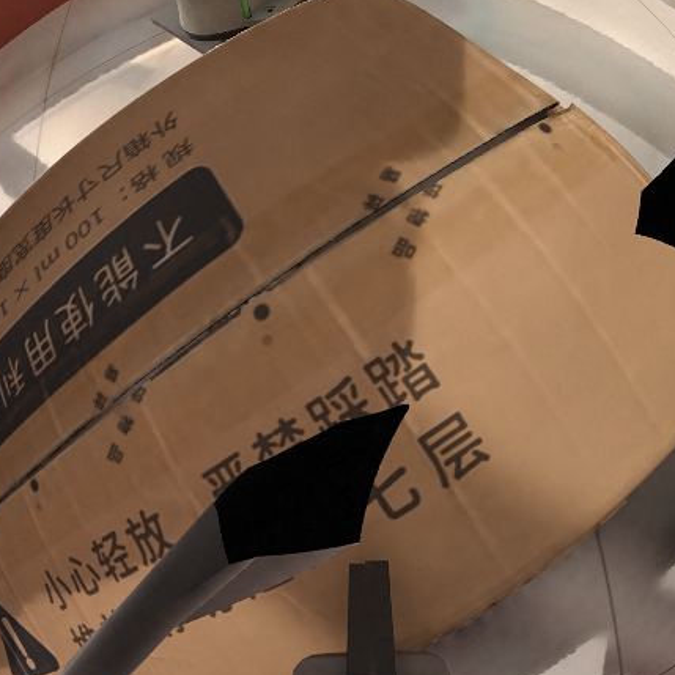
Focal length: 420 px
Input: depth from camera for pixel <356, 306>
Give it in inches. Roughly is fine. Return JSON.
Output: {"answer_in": 6}
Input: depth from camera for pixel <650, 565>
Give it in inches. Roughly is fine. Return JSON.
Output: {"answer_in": 13}
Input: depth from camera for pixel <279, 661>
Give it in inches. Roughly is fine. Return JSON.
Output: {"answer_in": 5}
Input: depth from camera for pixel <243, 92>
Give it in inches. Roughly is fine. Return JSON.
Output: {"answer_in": 7}
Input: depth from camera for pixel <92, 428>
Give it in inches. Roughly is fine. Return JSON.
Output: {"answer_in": 6}
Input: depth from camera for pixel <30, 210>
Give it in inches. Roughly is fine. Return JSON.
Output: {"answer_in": 7}
